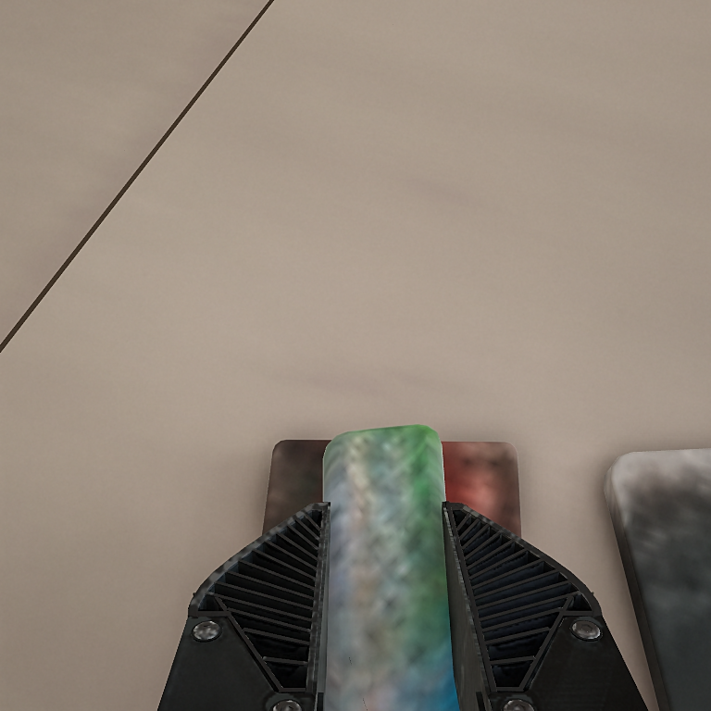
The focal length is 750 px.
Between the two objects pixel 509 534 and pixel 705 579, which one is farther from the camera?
pixel 705 579

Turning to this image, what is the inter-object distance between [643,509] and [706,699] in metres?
0.05

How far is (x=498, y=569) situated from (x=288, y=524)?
4.6 cm

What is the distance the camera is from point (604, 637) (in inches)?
5.11

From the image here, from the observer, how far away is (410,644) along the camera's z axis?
0.16 m

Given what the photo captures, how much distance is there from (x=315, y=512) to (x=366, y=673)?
1.40 inches

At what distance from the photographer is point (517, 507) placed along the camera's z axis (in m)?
0.23

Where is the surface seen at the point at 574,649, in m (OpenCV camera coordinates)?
(0.037, 0.050, 0.127)

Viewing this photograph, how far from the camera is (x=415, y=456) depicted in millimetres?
182

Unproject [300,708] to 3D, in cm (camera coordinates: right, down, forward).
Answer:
(-0.8, 5.4, 11.4)

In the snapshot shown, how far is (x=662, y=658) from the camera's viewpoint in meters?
0.21

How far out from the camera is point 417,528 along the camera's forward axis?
0.17 meters

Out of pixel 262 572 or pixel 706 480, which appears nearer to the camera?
pixel 262 572

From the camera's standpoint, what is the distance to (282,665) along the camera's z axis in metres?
0.12

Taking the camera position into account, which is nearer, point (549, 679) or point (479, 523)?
point (549, 679)

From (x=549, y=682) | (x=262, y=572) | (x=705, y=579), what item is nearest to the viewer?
(x=549, y=682)

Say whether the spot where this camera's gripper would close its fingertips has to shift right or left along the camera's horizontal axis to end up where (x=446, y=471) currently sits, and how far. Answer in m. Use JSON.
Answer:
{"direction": "right", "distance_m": 0.021}

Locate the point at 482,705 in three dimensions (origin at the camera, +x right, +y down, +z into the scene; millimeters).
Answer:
(20, 56, 119)

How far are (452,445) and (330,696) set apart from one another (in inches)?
3.86

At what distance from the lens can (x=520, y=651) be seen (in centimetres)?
13.1

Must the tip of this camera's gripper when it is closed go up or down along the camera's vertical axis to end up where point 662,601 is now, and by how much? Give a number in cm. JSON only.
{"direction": "down", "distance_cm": 2.5}

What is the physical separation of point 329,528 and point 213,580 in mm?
30

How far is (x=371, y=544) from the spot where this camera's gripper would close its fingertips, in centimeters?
1.0

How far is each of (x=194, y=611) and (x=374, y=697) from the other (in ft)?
0.14

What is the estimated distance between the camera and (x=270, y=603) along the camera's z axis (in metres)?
0.14

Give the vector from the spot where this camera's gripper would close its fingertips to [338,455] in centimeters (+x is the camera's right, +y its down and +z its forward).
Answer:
(-1.1, -2.2, 0.3)

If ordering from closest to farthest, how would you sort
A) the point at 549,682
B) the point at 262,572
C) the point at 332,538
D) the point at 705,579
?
the point at 549,682 → the point at 262,572 → the point at 332,538 → the point at 705,579
